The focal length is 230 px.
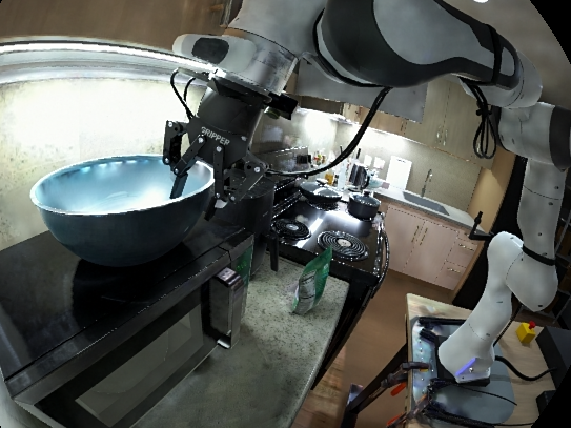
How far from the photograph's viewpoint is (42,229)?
12.23 inches

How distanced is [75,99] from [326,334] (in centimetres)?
84.2

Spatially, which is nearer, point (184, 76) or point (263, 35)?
point (263, 35)

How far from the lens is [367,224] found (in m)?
1.22

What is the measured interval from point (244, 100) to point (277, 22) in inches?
3.41

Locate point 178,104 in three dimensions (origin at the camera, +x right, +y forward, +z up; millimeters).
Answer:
(-311, 588, 326)

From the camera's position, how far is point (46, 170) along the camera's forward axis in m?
0.29

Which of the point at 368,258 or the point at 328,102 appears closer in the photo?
the point at 368,258

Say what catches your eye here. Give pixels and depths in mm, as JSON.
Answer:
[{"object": "oven", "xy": [363, 301], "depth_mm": 820}, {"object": "green bag", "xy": [318, 265], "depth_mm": 611}]

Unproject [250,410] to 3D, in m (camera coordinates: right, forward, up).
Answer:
(-0.060, 0.350, -0.395)

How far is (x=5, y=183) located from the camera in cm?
20.7

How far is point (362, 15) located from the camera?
106 mm

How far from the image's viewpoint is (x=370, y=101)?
2.000 ft

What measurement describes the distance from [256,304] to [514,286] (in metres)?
0.69

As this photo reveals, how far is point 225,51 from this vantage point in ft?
0.55

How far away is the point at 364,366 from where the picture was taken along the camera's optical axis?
1327mm

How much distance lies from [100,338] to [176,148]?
255mm

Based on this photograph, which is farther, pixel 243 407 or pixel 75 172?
pixel 243 407
